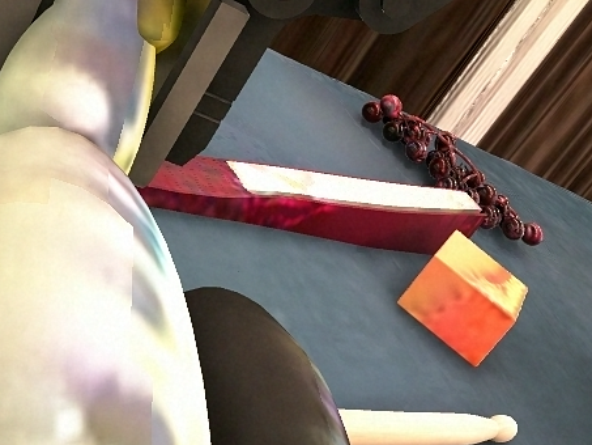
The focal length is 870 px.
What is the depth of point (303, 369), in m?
0.157
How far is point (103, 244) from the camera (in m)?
0.093
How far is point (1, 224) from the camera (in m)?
0.088
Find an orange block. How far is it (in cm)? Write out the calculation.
Pixel: (469, 293)
Edge pixels: (426, 265), (506, 332)
Span in pixels = √((506 - 426)² + (332 - 265)²) = 104 px
Physical span ≈ 5.6 cm
Depth = focal length × physical span / span in pixels = 870 × 5.6 / 104 = 46.8 cm
